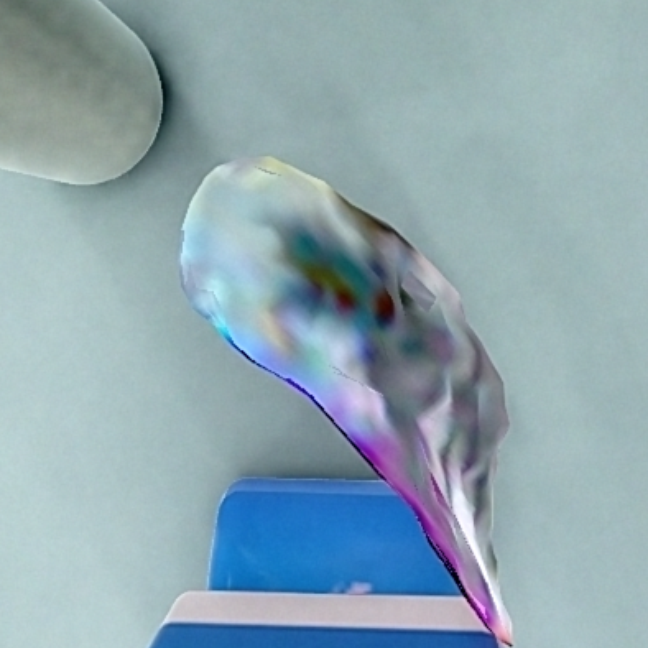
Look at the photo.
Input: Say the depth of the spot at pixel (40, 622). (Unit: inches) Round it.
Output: 11 in.
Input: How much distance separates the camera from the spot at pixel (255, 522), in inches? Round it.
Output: 9 in.
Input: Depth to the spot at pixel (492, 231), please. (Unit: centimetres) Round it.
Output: 25 cm.
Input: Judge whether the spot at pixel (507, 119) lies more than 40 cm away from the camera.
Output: No.
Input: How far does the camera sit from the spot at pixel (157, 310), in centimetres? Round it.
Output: 26 cm.
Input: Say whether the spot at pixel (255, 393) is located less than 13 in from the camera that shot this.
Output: Yes.
